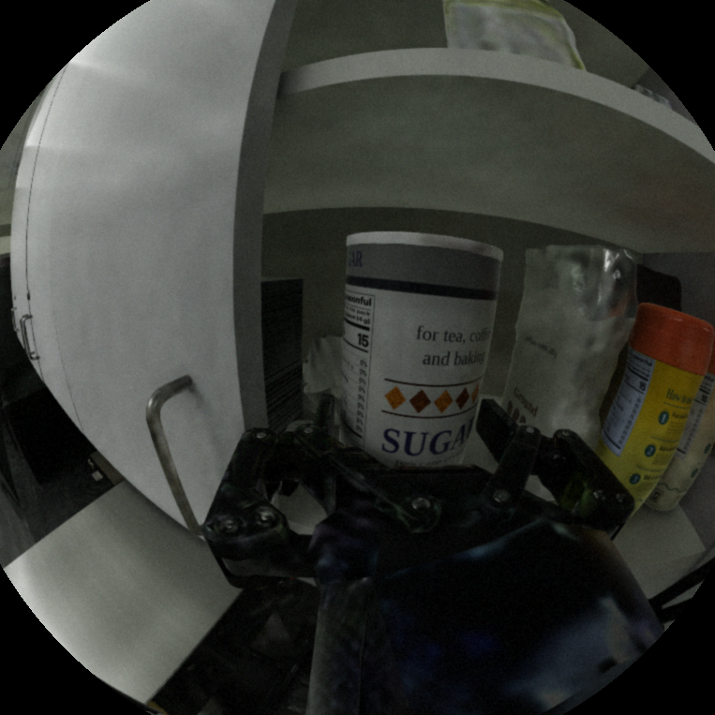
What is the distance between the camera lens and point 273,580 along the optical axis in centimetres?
6.5

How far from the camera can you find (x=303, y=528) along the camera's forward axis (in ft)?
0.556

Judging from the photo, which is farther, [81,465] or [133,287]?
[81,465]

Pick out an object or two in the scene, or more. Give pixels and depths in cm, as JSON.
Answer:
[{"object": "cabinet door", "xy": [48, 357], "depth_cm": 31.0}]

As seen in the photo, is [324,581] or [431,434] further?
[431,434]

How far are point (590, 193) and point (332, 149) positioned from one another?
209 millimetres

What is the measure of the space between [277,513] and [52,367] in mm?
598

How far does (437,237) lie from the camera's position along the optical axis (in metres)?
0.095

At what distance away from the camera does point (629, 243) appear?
229 mm

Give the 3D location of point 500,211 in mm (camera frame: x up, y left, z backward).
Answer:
(180, -176, -287)

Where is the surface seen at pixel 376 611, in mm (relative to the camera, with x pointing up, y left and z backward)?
(-41, -3, -33)

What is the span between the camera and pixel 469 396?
0.401ft

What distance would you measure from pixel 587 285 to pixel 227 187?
0.202 m

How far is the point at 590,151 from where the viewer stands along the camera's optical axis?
0.300 ft

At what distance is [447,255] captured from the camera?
3.82 inches

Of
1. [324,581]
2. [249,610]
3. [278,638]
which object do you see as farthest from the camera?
[278,638]

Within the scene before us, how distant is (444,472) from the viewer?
3.61 inches
